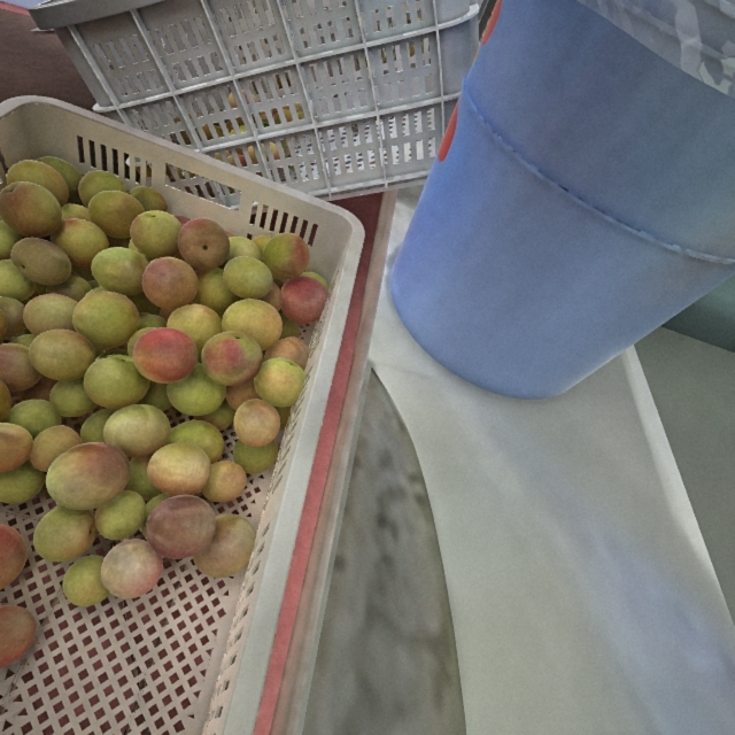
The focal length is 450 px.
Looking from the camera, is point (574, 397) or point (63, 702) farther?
point (574, 397)

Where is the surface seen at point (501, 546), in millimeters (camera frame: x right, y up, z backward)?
(110, -146, -370)

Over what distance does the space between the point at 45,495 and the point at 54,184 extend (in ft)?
1.094

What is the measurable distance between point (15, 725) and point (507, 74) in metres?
0.593

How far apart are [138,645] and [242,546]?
0.374 ft

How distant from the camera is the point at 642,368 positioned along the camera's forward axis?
1.921ft

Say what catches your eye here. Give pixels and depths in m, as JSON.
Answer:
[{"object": "plastic basket", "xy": [218, 709], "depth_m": 0.292}, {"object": "peach", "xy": [170, 275], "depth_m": 0.453}]

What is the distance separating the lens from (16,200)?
1.426 feet

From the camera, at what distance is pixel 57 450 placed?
1.281 feet

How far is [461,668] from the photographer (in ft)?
1.001

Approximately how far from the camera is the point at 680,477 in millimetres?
484

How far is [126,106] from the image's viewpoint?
0.582 m

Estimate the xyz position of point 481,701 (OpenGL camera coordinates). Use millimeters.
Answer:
(75, -220, -297)

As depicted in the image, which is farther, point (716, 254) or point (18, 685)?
point (18, 685)

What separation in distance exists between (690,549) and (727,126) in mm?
372

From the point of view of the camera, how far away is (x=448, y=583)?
0.338 metres

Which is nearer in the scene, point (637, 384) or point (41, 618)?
point (41, 618)

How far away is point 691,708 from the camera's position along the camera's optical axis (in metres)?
0.338
